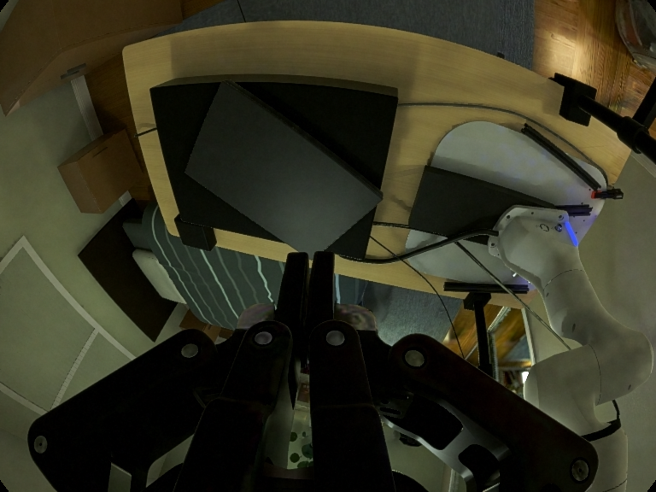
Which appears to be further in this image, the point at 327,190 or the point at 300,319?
the point at 327,190

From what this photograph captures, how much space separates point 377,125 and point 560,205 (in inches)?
18.20

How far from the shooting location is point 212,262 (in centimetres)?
182.3

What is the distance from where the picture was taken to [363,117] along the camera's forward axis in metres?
0.397

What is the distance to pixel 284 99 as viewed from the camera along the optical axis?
0.401 meters

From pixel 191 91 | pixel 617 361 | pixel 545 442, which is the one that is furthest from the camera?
pixel 191 91

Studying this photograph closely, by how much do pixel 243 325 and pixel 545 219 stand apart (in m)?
0.632

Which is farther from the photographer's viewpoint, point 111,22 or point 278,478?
point 111,22

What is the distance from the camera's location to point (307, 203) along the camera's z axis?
0.509m

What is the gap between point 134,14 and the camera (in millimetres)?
725

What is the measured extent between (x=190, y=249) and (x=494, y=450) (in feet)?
6.586

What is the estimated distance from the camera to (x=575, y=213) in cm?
45.3

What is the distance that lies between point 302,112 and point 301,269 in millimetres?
392

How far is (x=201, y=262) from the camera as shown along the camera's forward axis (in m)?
1.860

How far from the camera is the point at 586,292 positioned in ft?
1.099

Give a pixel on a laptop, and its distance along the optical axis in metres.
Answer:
(309, 196), 0.496 metres

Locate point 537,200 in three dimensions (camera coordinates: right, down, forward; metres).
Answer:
(0.448, -0.098, 0.471)

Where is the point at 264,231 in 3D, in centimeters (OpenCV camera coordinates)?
(-14.4, -3.4, 61.6)
